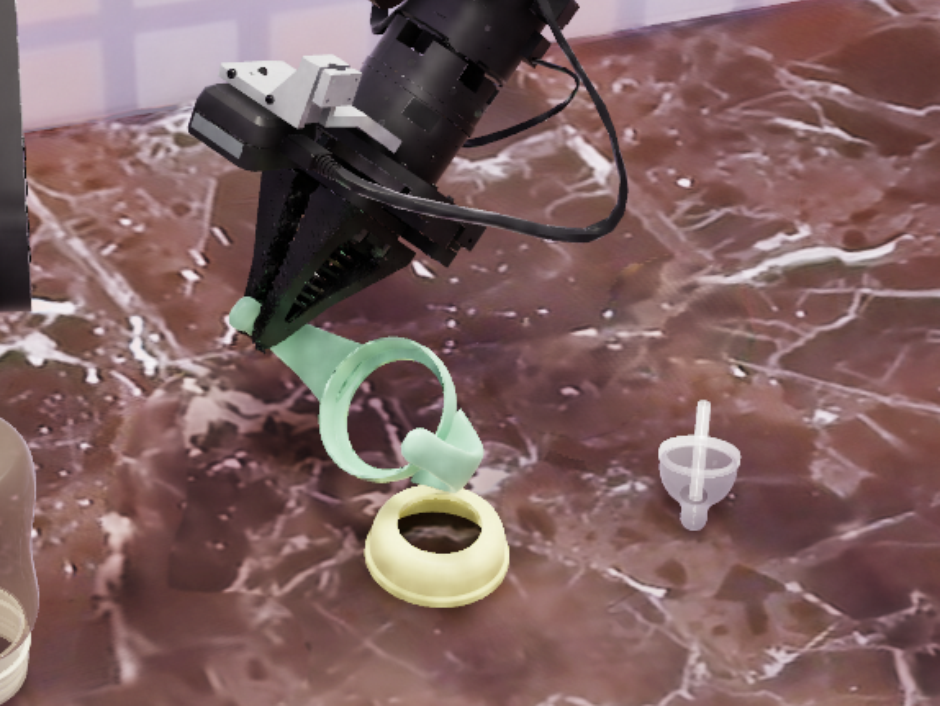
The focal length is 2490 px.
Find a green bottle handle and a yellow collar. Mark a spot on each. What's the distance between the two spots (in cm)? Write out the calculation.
Green bottle handle: pixel (315, 354), depth ≈ 113.1 cm
Yellow collar: pixel (387, 564), depth ≈ 109.0 cm
Gap across the image ≈ 9.7 cm
Depth gap = 113.1 - 109.0 = 4.1 cm
Distance = √(gap across the image² + depth gap²) = √(9.7² + 4.1²) = 10.5 cm
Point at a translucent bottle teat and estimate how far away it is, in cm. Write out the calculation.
Pixel: (693, 484)
Edges: (668, 439), (728, 492)
Size in the image = √((728 - 668)² + (492 - 439)²) = 80 px
Actual size ≈ 3.6 cm
Distance from the camera = focal length × actual size / size in the image = 2490 × 3.6 / 80 = 112.0 cm
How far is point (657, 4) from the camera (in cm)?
146.6
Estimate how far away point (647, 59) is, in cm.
144.2
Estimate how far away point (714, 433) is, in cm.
118.9
